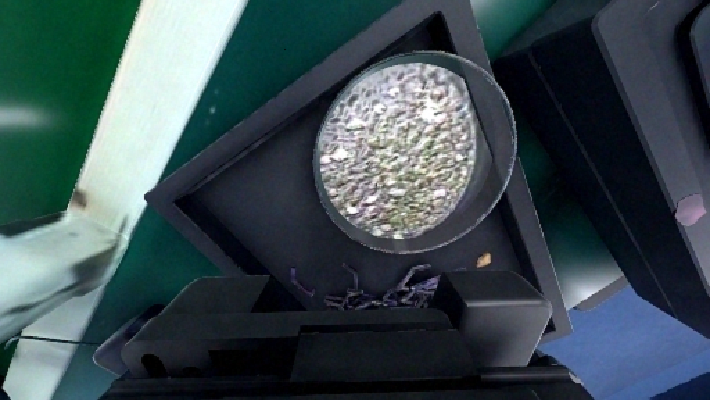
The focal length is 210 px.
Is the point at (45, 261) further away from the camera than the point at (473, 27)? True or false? true
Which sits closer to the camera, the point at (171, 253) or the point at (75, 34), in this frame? the point at (75, 34)
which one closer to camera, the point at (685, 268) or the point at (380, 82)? the point at (380, 82)
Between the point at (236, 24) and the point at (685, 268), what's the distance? 325 mm
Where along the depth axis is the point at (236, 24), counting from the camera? 126 mm
